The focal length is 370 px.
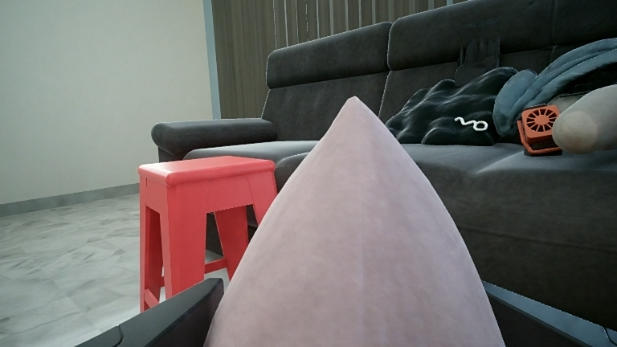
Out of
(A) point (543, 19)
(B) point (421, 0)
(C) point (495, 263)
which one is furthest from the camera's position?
(B) point (421, 0)

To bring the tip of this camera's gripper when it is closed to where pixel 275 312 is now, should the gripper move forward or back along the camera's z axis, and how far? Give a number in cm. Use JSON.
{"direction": "back", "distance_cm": 4.7}

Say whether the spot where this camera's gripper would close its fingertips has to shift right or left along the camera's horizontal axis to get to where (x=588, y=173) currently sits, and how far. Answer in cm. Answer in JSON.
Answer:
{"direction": "right", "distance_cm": 43.3}

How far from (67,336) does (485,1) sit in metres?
1.600

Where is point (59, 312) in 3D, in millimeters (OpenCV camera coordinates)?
(-766, 428, 1124)

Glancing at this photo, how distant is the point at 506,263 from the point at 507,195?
0.376 feet

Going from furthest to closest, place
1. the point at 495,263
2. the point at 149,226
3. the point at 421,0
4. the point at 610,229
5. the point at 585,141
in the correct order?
the point at 421,0 > the point at 149,226 > the point at 495,263 > the point at 585,141 > the point at 610,229

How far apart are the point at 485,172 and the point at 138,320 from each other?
72.3 centimetres

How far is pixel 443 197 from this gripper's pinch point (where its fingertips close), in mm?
643

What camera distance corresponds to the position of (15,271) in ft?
4.841

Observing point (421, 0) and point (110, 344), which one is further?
point (421, 0)

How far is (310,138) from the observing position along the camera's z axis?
1649 mm

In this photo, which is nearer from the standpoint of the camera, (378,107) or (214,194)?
(214,194)

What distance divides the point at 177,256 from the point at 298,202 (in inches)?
27.96

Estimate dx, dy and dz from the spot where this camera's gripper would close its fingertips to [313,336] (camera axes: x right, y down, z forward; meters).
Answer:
(-0.007, -0.012, -0.053)

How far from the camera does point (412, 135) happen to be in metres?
1.076

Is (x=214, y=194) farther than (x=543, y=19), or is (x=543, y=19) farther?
(x=543, y=19)

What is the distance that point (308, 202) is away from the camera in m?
0.063

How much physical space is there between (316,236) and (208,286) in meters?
0.048

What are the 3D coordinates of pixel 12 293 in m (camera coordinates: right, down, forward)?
(-1.032, 0.419, 1.276)

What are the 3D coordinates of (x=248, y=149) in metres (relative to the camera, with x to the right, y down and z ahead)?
(-0.211, -0.083, 1.288)

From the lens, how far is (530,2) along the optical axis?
1092 mm

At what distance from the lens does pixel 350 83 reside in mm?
1580

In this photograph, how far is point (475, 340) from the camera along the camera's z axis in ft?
0.187

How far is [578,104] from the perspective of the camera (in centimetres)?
59.2

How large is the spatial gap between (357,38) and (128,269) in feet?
4.329

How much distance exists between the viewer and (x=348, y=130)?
0.065m
